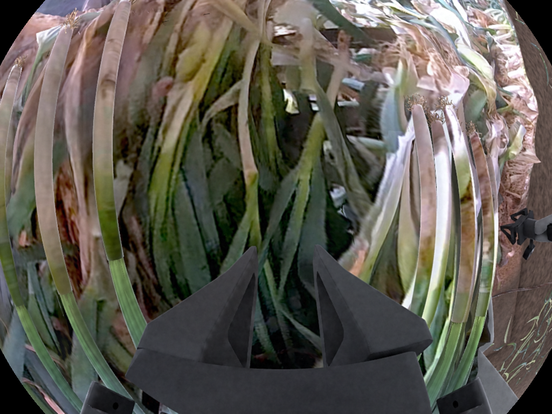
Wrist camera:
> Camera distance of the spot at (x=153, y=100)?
16.4 centimeters
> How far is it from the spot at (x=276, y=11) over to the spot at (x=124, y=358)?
52.5 centimeters
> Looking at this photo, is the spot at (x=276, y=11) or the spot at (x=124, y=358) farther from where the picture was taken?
the spot at (x=276, y=11)
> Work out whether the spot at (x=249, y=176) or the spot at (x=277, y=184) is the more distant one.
the spot at (x=277, y=184)
